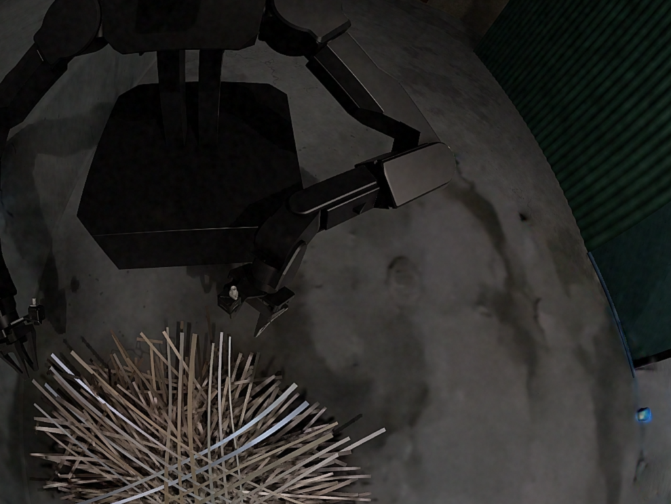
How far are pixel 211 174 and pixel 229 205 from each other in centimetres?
10.9

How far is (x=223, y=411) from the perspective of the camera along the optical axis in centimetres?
62.5

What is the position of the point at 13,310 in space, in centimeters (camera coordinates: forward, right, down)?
(27.7, -56.3, 10.1)

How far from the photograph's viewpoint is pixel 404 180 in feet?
1.51

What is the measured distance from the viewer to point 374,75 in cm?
42.7

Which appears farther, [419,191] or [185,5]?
[419,191]

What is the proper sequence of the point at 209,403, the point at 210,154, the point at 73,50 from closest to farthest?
the point at 73,50
the point at 209,403
the point at 210,154

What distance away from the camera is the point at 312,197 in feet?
1.44

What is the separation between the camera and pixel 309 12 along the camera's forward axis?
1.143 ft

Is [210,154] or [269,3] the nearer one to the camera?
[269,3]

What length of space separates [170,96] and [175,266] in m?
0.46

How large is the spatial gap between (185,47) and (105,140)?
1.648 ft

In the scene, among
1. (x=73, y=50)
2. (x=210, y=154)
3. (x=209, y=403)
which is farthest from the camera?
(x=210, y=154)

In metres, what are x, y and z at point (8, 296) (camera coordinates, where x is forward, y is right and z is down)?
(0.271, -0.570, 0.078)

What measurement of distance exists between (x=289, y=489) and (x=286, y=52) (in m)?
0.99

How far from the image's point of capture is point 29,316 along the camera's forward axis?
0.29 m

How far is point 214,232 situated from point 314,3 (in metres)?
0.52

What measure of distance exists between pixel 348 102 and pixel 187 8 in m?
0.31

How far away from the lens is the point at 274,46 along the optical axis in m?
0.42

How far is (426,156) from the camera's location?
47.2 cm

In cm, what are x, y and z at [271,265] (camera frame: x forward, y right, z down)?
(43.0, -9.6, 2.0)

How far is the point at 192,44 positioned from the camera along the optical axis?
34.7cm

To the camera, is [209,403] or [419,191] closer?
[419,191]
